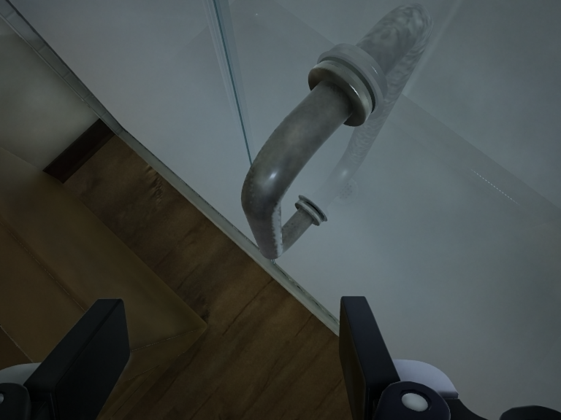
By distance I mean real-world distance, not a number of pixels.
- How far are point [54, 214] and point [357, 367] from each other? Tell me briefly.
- Roughly 92.2 centimetres.
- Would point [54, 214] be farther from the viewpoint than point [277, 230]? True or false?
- true
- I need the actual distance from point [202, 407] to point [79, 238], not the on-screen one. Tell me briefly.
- I'd say 69.0 centimetres.
